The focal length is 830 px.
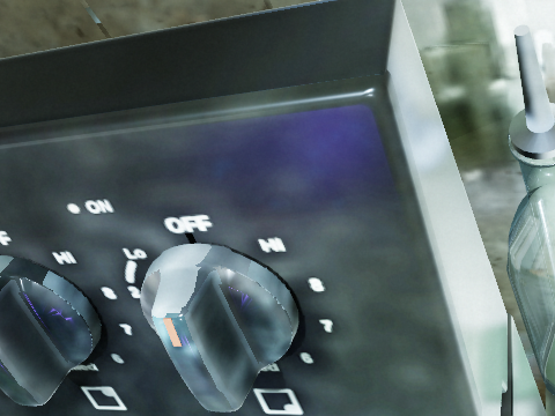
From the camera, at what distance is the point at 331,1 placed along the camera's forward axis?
8.80 inches

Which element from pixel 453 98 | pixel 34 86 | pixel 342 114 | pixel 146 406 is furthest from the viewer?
pixel 453 98

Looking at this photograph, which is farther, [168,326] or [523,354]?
[523,354]

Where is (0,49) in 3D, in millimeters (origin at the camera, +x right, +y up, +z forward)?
(-122, 70, 367)

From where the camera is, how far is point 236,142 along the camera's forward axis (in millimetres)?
219

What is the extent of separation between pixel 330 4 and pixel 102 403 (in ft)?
0.607

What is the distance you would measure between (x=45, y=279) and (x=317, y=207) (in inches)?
3.95

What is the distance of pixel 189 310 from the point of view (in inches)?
9.10

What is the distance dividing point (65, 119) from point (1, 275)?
6.5 centimetres

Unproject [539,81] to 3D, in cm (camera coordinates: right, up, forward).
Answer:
(9.0, 4.3, 28.6)

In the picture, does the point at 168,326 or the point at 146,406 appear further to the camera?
the point at 146,406

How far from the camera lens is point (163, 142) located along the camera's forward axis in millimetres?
225

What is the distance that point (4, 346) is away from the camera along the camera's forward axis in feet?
0.877

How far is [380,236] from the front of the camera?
228mm

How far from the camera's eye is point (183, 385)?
0.302 metres

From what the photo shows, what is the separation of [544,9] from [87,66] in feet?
0.536

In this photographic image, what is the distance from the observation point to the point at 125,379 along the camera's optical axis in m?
0.309
